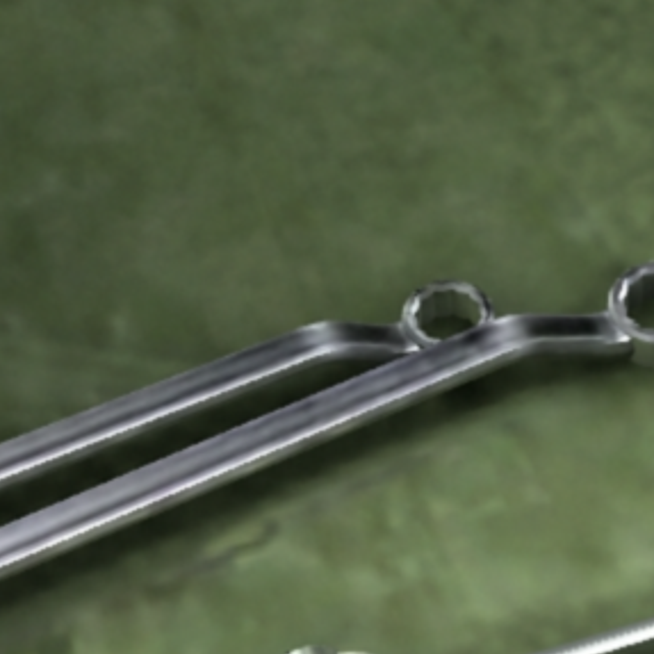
**How far is the spot at pixel (402, 14) from where the picture was taken? Answer in m.**
0.887m.

**Report the depth value at the spot at pixel (422, 627). Answer in m.**
0.790m from the camera.

**In this picture, how far from the camera is the spot at pixel (331, 199)? Answer in m.**
It's 0.857m away.

**Estimate how far from the lens the spot at pixel (317, 53) is. Answer in m.**
It's roughly 0.881m from the lens.

**Need depth of the spot at pixel (522, 197) from the camera. Answer in m.**
Looks like 0.854m.

**Using depth, how far is the spot at pixel (447, 217) from the spot at pixel (402, 14)? Answer in m.**
Roughly 0.056m in a straight line.

